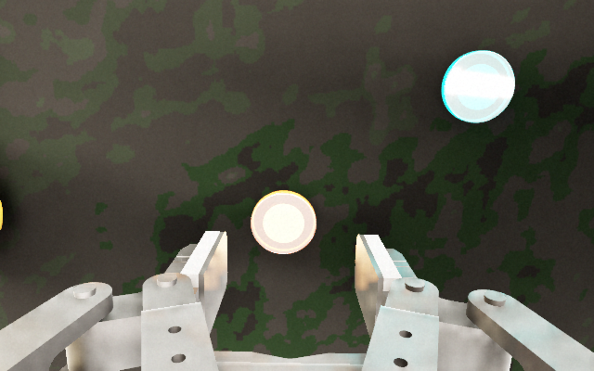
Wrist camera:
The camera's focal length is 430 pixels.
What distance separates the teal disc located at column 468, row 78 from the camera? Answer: The depth of the teal disc located at column 468, row 78 is 17.4 cm.
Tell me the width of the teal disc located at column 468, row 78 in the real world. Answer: The width of the teal disc located at column 468, row 78 is 3.0 cm.
